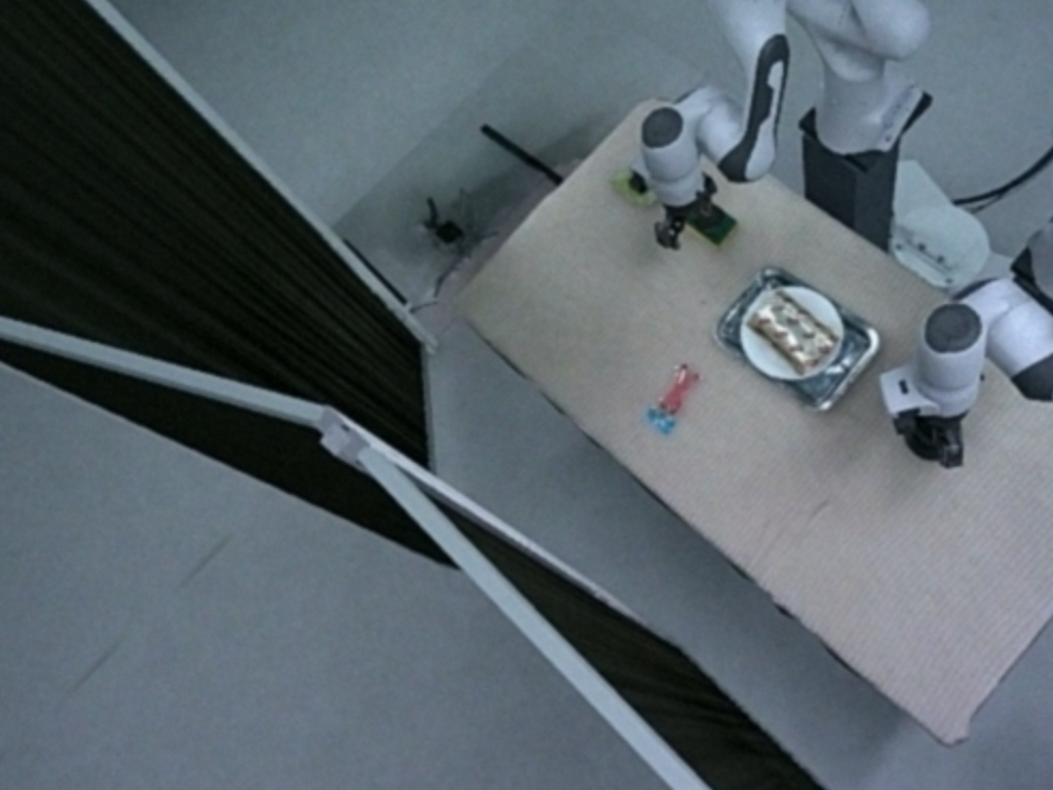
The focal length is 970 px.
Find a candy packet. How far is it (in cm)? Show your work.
Pixel: (664, 420)
Edge pixels: (656, 425), (692, 368)
Apparent size = √((692 − 656)² + (425 − 368)²) = 67 px
Physical size ≈ 12.4 cm
Depth = focal length × physical size / apparent size = 970 × 12.4 / 67 = 179.5 cm
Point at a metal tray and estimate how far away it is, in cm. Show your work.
Pixel: (855, 350)
Edge pixels: (740, 295), (855, 377)
Apparent size = √((855 − 740)² + (377 − 295)²) = 141 px
Physical size ≈ 26.3 cm
Depth = focal length × physical size / apparent size = 970 × 26.3 / 141 = 180.9 cm
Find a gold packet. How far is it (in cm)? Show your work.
Pixel: (784, 320)
Edge pixels: (764, 302), (823, 358)
Apparent size = √((823 − 764)² + (358 − 302)²) = 81 px
Physical size ≈ 15.2 cm
Depth = focal length × physical size / apparent size = 970 × 15.2 / 81 = 182.0 cm
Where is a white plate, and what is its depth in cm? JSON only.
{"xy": [767, 356], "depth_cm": 178.5}
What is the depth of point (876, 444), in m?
1.69
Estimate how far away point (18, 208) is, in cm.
122.9
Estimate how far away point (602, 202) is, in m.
1.99
